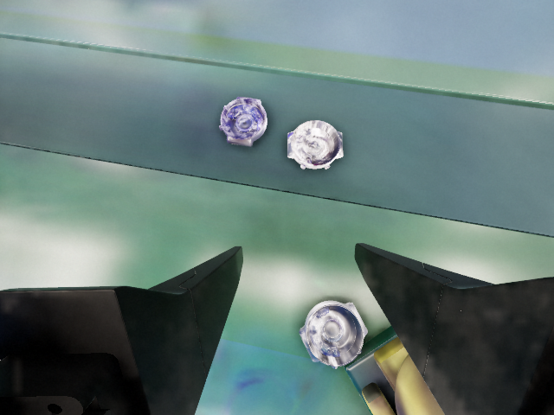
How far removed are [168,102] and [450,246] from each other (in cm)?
30.5

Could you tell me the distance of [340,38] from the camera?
188 mm

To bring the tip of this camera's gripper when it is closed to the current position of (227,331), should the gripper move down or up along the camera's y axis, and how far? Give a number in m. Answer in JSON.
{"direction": "down", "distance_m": 0.077}

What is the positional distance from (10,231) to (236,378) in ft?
0.823

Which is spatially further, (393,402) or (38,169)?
(38,169)

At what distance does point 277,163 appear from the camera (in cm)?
17.4

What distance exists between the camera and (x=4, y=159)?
0.593ft

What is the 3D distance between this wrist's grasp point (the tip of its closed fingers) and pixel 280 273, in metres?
0.058

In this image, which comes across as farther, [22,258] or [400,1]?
[400,1]

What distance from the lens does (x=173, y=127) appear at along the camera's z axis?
0.184 m

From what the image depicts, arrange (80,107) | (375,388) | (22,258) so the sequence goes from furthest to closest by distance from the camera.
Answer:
(80,107)
(22,258)
(375,388)

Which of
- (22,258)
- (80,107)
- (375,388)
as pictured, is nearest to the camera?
(375,388)

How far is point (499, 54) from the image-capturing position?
17.9 centimetres

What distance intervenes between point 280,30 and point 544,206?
30.6 cm

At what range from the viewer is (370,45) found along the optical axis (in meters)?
0.186

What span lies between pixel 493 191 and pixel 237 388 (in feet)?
0.927

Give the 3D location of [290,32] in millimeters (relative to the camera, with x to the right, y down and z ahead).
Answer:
(14, -189, 191)

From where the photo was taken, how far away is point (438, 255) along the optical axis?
0.503 ft

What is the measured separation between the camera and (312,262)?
0.156 meters

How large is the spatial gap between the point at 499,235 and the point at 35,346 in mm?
269

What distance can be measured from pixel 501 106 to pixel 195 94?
30.9cm

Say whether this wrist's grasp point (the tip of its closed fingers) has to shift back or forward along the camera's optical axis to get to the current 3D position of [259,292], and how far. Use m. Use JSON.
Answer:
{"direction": "forward", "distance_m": 0.047}

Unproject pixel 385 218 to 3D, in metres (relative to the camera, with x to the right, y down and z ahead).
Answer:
(0.097, 0.010, 0.159)

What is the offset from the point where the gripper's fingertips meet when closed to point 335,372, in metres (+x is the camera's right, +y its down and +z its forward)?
(0.034, 0.105, 0.036)

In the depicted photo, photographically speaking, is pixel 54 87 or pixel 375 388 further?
pixel 54 87

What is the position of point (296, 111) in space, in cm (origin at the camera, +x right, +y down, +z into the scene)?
(2.0, -9.9, 18.2)

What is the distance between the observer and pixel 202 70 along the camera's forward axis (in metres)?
0.193
